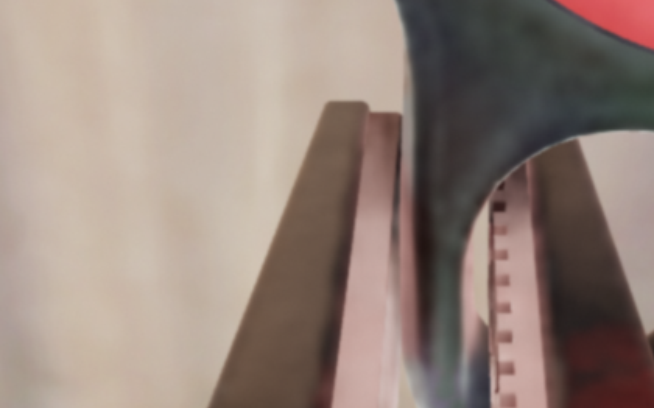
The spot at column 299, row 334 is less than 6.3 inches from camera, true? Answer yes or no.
yes
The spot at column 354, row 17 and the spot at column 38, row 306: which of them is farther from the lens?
spot at column 38, row 306
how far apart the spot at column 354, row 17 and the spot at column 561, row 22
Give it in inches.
6.0
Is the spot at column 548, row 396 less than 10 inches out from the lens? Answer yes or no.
yes
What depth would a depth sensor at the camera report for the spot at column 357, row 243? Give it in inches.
5.1
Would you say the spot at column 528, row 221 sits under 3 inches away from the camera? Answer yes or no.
no
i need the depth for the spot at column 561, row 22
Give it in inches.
4.6
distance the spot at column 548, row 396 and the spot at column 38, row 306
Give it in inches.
8.5
